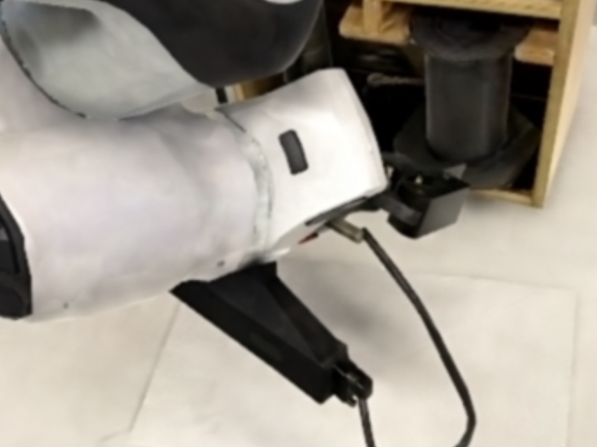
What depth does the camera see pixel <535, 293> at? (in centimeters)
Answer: 58.9
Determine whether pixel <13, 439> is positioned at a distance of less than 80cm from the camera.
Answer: yes
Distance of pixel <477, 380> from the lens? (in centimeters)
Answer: 55.3
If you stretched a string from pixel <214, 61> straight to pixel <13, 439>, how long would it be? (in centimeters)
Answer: 41.1
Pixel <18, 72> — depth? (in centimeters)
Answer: 31.2
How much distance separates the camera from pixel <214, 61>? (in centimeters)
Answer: 27.6
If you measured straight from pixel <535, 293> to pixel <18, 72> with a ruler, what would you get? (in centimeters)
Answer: 41.3
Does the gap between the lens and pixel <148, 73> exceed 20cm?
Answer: yes
